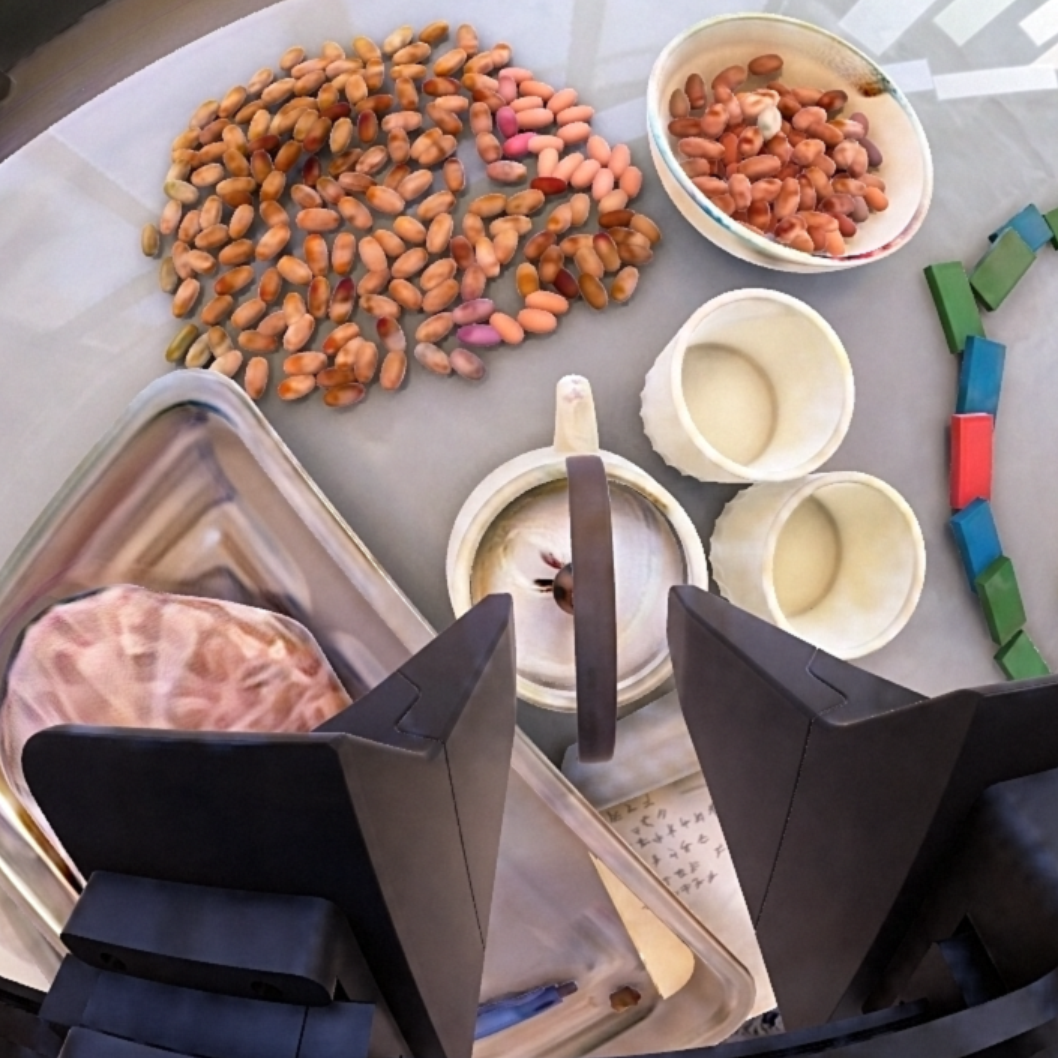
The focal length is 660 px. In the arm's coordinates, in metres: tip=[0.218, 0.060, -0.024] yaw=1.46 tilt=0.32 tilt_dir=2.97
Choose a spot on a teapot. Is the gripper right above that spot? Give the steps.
Teapot: at (580, 465)
Spot straight below the gripper: (580, 599)
Error right in the image: about 0.003 m
Error up in the image: about 0.028 m
Image right, in the arm's axes = (cos(yaw), sin(yaw)) = (cos(1.46), sin(1.46)) = (0.111, 0.994)
Image up, in the arm's axes = (-sin(yaw), cos(yaw)) = (-0.994, 0.111)
Move = error right * image right + error up * image up = 0.003 * (0.111, 0.994) + 0.028 * (-0.994, 0.111) = (-0.027, 0.006) m
New position = tip + move = (0.218, 0.060) + (-0.027, 0.006) = (0.191, 0.066) m
Length of the move = sqrt((-0.027)^2 + 0.006^2) = 0.028 m
Lined up (within 0.02 m)? 0.028 >= 0.02, so no
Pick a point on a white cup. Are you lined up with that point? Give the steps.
White cup: at (764, 392)
Spot straight below the gripper: (580, 599)
Error right in the image: about 0.092 m
Error up in the image: about 0.063 m
Image right, in the arm's axes = (cos(yaw), sin(yaw)) = (cos(1.46), sin(1.46)) = (0.111, 0.994)
Image up, in the arm's axes = (-sin(yaw), cos(yaw)) = (-0.994, 0.111)
Move = error right * image right + error up * image up = 0.092 * (0.111, 0.994) + 0.063 * (-0.994, 0.111) = (-0.052, 0.098) m
New position = tip + move = (0.218, 0.060) + (-0.052, 0.098) = (0.166, 0.158) m
Length of the move = sqrt((-0.052)^2 + 0.098^2) = 0.111 m
Lined up (within 0.02 m)? 0.111 >= 0.02, so no
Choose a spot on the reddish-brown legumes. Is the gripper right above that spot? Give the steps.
Reddish-brown legumes: at (799, 168)
Spot straight below the gripper: (580, 599)
Error right in the image: about 0.107 m
Error up in the image: about 0.157 m
Image right, in the arm's axes = (cos(yaw), sin(yaw)) = (cos(1.46), sin(1.46)) = (0.111, 0.994)
Image up, in the arm's axes = (-sin(yaw), cos(yaw)) = (-0.994, 0.111)
Move = error right * image right + error up * image up = 0.107 * (0.111, 0.994) + 0.157 * (-0.994, 0.111) = (-0.144, 0.124) m
New position = tip + move = (0.218, 0.060) + (-0.144, 0.124) = (0.074, 0.184) m
Length of the move = sqrt((-0.144)^2 + 0.124^2) = 0.190 m
Lined up (within 0.02 m)? 0.190 >= 0.02, so no
